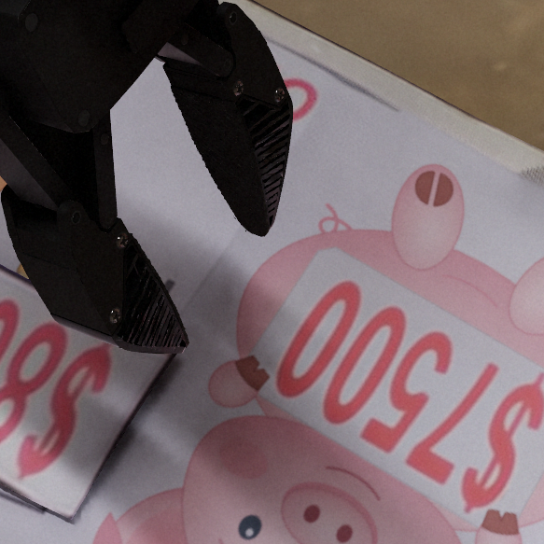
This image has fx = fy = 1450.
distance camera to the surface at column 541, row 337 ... 645 millimetres
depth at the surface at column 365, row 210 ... 665 millimetres
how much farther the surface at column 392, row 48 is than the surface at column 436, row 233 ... 1009 millimetres
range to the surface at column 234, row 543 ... 599 millimetres
